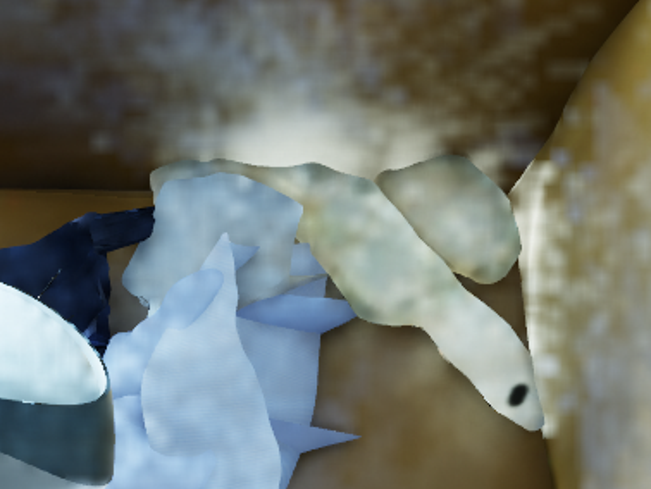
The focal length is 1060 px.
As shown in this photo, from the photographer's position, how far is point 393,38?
65.6cm

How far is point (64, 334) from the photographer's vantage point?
0.365m

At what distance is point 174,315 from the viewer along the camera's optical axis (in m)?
0.605

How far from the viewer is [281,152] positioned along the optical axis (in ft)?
2.531

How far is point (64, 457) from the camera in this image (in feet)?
1.078

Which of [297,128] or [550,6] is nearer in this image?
[550,6]

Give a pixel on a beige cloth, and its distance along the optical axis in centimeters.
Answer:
(386, 252), 74.9 centimeters

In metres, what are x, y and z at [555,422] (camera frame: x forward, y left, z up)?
(0.668, -0.144, -0.112)

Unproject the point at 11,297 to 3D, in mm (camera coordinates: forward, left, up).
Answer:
(361, 106, -18)

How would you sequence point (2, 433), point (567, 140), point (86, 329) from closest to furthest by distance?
point (2, 433) → point (86, 329) → point (567, 140)

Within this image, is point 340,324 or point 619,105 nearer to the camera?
point 619,105

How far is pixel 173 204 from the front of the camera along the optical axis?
724 millimetres

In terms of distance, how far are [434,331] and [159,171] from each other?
234mm

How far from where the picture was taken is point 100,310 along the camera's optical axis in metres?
0.643

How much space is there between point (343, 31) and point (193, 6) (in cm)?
9.3

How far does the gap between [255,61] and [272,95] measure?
0.040 metres

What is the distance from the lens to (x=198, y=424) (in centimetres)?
57.0

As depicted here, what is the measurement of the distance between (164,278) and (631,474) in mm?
301
